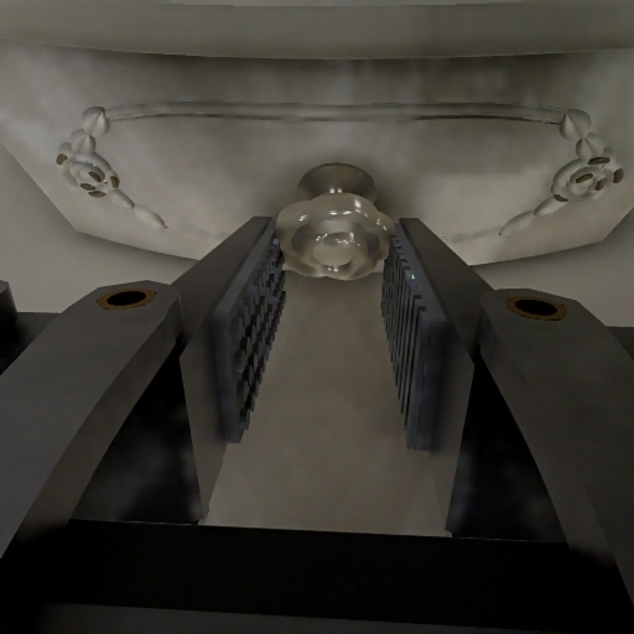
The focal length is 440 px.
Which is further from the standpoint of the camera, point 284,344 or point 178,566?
point 284,344

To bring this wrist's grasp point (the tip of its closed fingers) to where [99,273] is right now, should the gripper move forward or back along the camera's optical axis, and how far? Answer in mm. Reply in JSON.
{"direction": "forward", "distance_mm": 37}

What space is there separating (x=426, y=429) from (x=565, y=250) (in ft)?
0.359

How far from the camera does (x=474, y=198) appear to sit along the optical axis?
0.359ft

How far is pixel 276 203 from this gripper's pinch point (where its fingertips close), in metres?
0.023

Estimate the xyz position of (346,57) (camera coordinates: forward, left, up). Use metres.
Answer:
(0.066, -0.004, 0.039)

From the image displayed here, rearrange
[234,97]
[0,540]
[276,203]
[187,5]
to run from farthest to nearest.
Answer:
1. [276,203]
2. [234,97]
3. [187,5]
4. [0,540]

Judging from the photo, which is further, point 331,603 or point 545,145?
point 545,145

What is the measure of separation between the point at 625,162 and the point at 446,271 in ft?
0.237

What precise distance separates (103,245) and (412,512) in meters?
0.128

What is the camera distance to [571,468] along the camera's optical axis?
2.6cm

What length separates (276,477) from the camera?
0.114 metres

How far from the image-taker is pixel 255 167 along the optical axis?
101mm

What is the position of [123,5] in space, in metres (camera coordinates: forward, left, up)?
(0.062, 0.028, 0.044)

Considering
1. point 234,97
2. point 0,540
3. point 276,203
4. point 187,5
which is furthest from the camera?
point 276,203

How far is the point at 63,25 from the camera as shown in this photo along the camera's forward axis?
0.217 ft

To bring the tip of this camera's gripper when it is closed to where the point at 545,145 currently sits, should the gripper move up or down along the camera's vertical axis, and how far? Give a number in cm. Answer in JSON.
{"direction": "up", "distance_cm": 2.6}

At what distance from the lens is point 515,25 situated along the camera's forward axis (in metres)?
0.061

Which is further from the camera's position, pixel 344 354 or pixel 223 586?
pixel 344 354

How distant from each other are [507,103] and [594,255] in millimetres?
80

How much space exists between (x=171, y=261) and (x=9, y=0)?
8.6 cm

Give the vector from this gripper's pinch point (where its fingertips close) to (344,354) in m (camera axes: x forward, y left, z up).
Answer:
(0.022, -0.004, -0.023)

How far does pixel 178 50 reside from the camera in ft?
0.220

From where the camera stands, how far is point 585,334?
0.040 meters

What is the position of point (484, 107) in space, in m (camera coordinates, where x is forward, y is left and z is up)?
(0.085, -0.032, 0.041)

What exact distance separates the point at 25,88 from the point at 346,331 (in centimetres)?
9.7

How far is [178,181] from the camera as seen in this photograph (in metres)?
0.109
